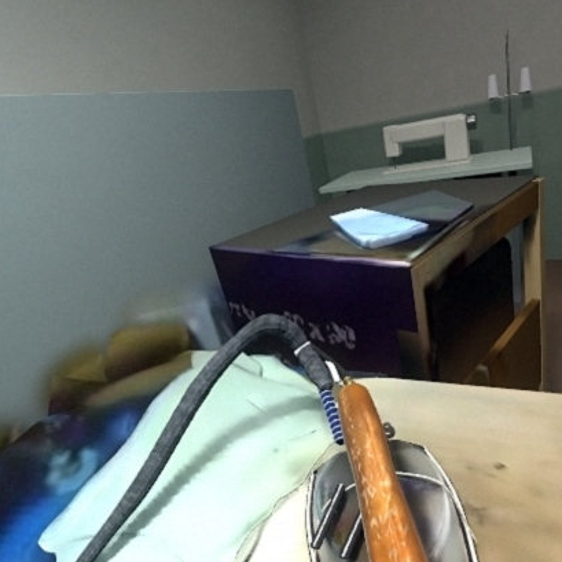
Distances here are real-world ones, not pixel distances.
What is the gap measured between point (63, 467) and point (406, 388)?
0.406 meters

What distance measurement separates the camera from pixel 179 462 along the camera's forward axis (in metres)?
0.471

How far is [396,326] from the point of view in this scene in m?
0.654

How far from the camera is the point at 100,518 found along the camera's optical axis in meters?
0.428

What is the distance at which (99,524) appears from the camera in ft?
1.392

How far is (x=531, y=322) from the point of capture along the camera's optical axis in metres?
0.992

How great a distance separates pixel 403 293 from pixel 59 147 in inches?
23.12

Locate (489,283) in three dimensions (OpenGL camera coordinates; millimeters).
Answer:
(497, -5, -938)

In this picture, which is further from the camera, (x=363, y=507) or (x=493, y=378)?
(x=493, y=378)

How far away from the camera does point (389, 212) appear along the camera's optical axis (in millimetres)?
887

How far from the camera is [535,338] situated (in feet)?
3.373

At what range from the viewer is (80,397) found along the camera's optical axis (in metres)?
0.605

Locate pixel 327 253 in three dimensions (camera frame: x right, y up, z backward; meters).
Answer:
(0.088, 0.051, -0.739)

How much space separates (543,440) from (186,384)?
415 mm

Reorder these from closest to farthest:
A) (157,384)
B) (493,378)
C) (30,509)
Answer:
(30,509), (157,384), (493,378)

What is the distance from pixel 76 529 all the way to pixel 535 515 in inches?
16.20

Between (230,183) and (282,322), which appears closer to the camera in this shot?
(282,322)
